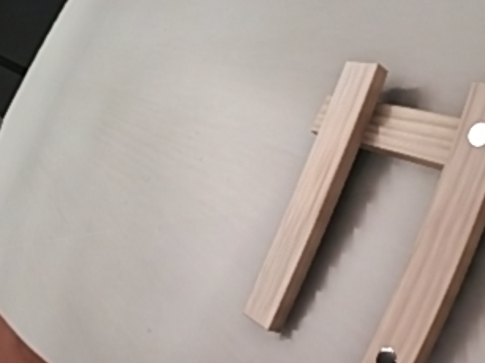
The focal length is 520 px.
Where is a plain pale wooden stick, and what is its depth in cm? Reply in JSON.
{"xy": [367, 84], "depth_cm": 18.1}
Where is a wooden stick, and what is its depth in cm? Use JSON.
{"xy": [414, 329], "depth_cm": 14.2}
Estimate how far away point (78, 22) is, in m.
0.65
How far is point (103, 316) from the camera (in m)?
0.31
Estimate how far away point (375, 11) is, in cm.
21.4
